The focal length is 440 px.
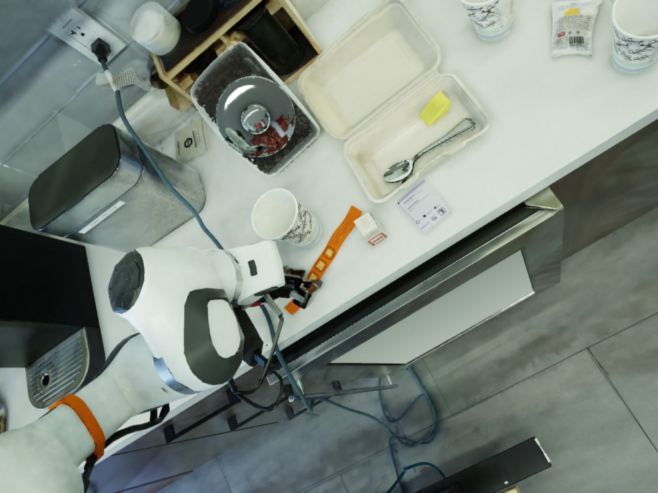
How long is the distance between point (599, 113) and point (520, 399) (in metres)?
1.005

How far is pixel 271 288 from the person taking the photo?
580mm

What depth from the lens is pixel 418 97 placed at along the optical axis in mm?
759

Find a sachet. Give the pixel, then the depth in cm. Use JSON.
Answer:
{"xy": [565, 20], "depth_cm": 68.4}

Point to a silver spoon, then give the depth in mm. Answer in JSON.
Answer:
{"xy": [394, 172], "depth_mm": 759}

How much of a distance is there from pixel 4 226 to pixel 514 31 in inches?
41.85

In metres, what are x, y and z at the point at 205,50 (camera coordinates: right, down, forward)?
(-0.230, -0.365, 0.831)

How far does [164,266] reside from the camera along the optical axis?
1.625 ft

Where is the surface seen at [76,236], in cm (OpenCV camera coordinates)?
(-49.4, -2.0, 88.1)

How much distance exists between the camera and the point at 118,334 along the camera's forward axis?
98.3 cm

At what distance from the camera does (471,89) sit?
74.3 cm

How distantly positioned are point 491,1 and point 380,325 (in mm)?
555

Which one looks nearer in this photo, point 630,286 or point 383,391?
point 630,286

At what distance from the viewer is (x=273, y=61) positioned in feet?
2.962

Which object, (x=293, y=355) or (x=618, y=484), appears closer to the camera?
(x=293, y=355)

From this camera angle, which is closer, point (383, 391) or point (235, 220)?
point (235, 220)

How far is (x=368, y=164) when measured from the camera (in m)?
0.799

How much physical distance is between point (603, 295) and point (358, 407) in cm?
88.8

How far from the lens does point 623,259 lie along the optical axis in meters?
1.322

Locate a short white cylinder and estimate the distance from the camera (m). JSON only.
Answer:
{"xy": [163, 32], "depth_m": 0.788}
